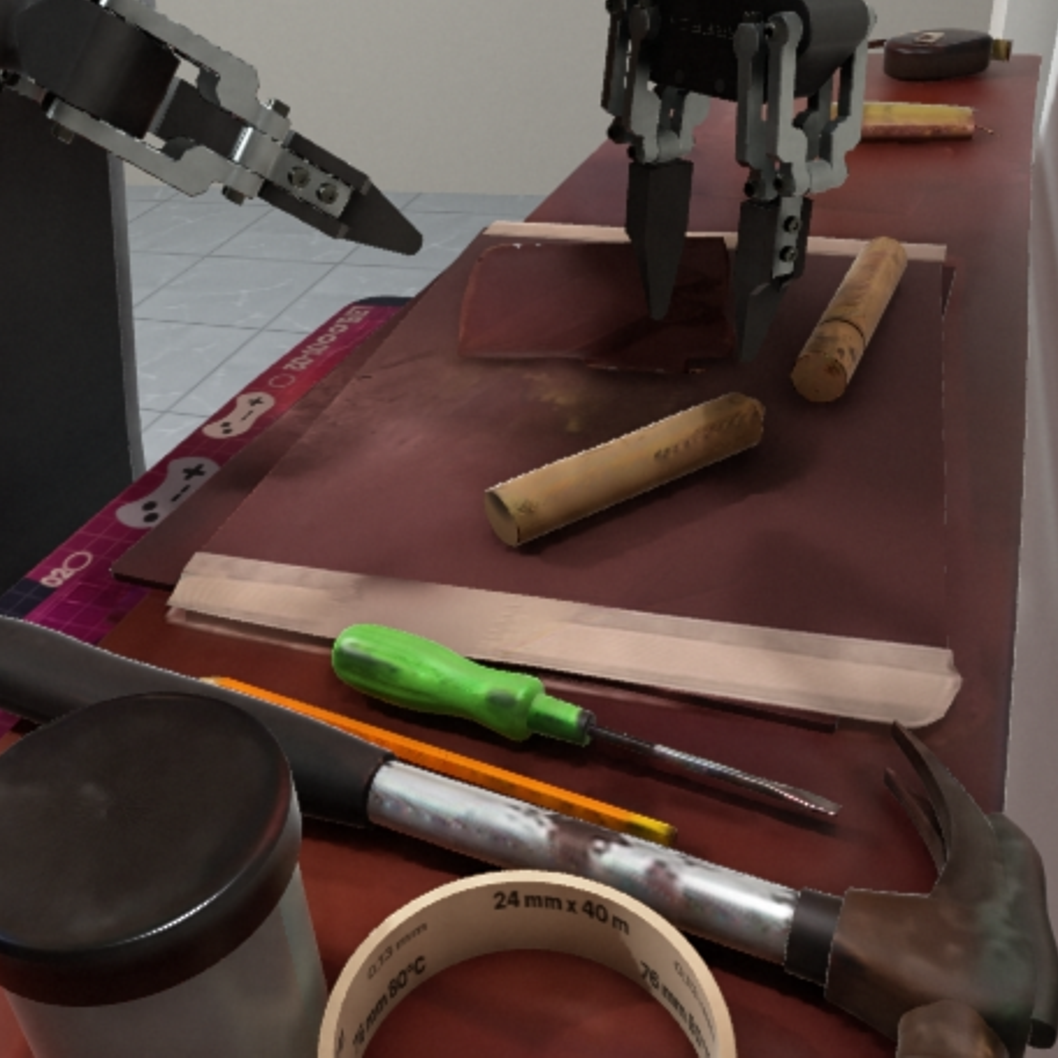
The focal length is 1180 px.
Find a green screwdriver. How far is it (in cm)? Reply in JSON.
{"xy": [525, 704], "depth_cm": 35.1}
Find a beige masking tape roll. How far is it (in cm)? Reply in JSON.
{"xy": [634, 936], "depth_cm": 27.9}
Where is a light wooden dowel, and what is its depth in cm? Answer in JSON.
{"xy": [878, 277], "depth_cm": 55.6}
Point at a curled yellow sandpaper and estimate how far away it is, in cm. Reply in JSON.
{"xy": [873, 131], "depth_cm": 81.1}
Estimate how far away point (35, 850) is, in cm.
23.4
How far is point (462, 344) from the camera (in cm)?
58.3
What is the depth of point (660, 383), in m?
0.535
